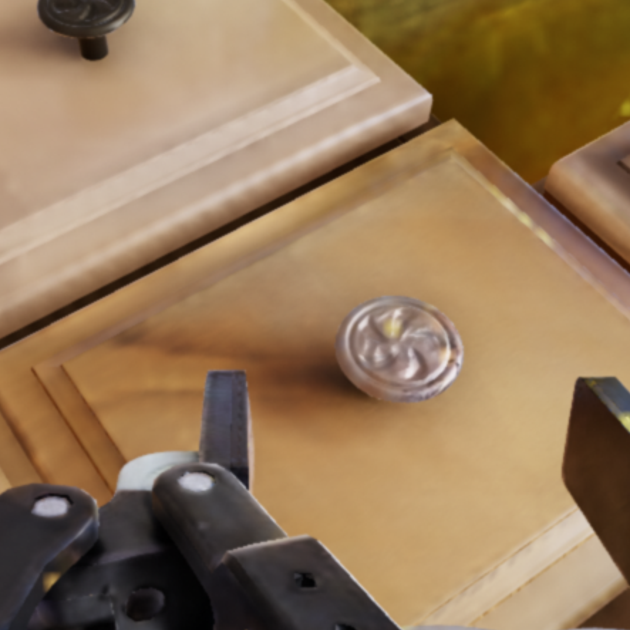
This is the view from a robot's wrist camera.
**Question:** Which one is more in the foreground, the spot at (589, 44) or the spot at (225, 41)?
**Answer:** The spot at (225, 41) sits closer.

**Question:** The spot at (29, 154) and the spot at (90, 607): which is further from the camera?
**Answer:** Probably the spot at (29, 154).

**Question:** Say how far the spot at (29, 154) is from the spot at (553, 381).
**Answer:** Approximately 16.9 cm.

